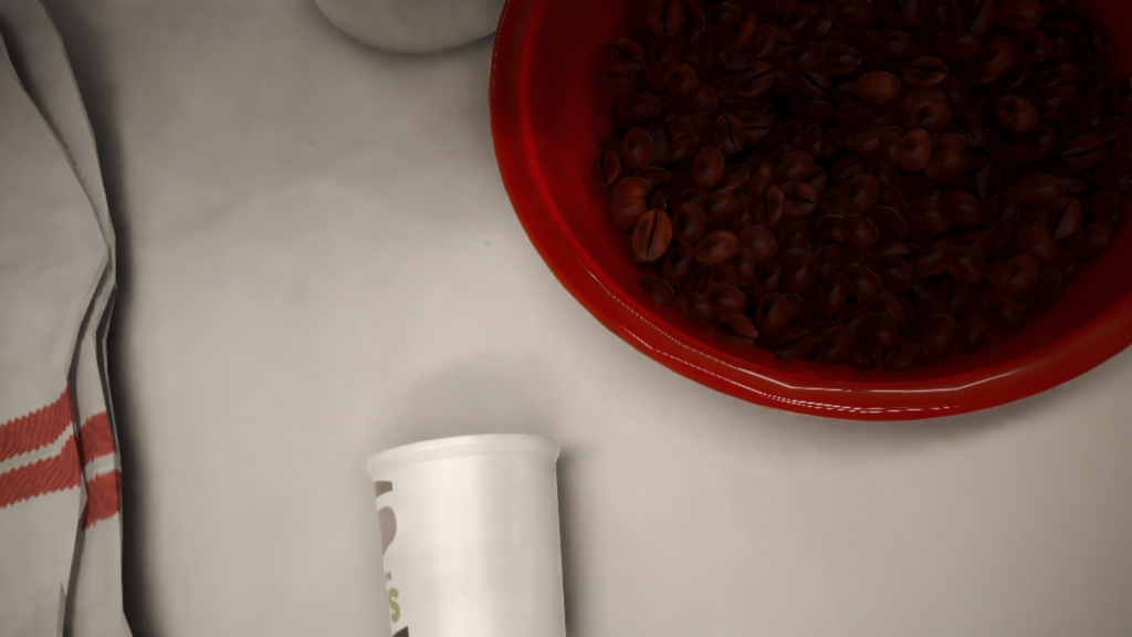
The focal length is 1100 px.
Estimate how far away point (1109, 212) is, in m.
0.24
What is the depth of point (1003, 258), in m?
0.26
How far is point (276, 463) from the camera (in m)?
0.29
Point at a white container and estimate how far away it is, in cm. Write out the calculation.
Location: (464, 495)
Opposite edges: (380, 539), (559, 534)
Apparent span = sqrt((559 - 380)**2 + (539 - 534)**2) = 179 px
Real span ~ 4.0 cm
Distance from the camera = focal length * real span / apparent span = 1100 * 4.0 / 179 = 24.6 cm
